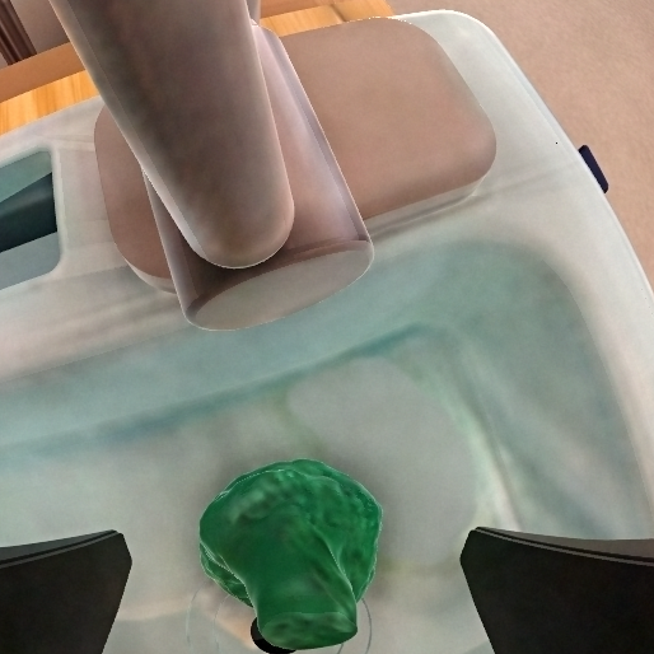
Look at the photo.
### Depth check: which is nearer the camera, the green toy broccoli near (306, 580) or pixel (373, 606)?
the green toy broccoli near (306, 580)

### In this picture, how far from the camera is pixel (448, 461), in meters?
about 0.147 m

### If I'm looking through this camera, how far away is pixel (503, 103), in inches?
about 4.3 in

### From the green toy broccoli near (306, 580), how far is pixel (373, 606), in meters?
about 0.066 m

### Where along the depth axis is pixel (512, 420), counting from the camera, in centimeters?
about 13.9 cm

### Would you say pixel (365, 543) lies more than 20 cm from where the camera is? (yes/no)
no

